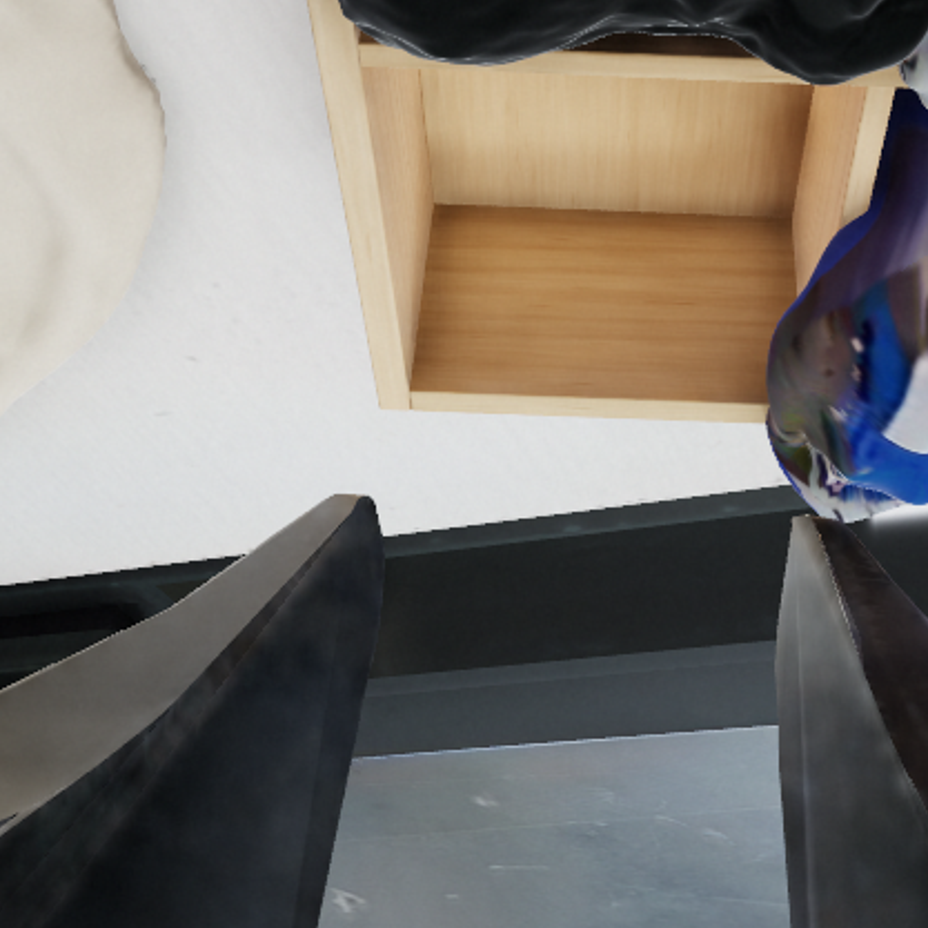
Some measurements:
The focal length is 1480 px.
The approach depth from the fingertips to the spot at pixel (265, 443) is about 13.9 centimeters.
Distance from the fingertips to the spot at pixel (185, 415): 25.0 centimeters.
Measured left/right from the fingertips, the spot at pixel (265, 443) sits 9.7 centimeters to the left.
